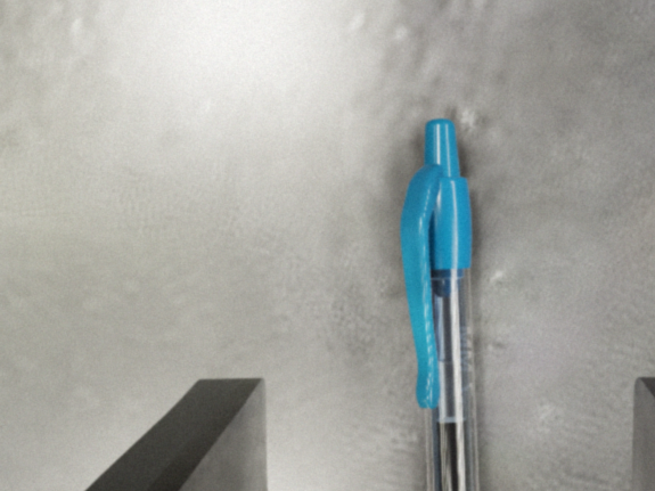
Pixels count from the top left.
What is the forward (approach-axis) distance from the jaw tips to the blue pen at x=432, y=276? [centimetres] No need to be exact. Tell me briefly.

6 centimeters forward.

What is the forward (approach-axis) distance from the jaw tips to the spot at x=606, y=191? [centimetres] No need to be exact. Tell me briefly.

8 centimeters forward.

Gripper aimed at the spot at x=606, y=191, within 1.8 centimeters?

No

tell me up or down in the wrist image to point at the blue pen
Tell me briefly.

Go up to aim at the blue pen.

